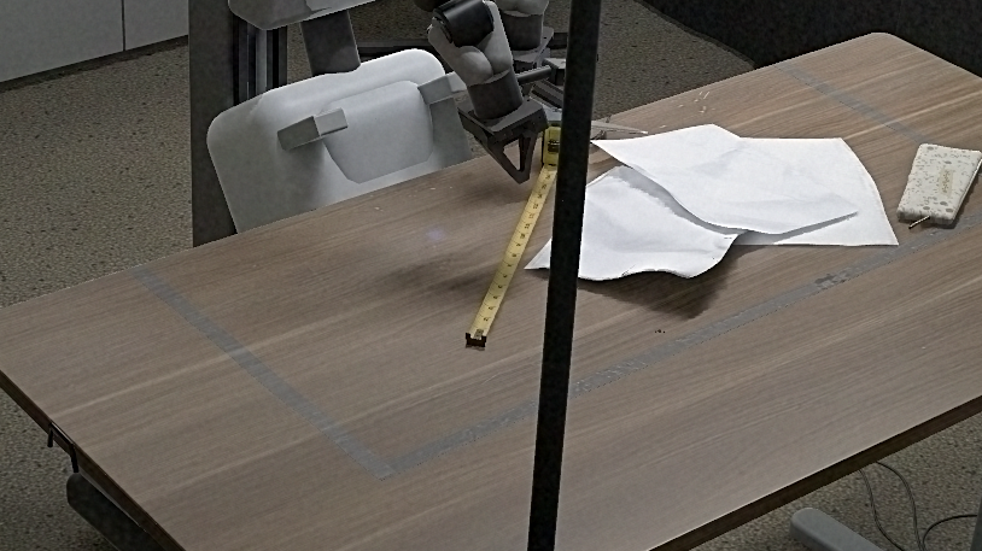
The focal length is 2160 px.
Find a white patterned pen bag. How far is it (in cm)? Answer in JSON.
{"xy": [923, 195], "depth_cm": 266.9}
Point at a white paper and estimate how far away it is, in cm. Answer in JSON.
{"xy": [763, 195], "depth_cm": 267.1}
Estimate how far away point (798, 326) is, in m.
2.42
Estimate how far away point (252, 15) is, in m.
2.84
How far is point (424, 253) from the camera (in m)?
2.52
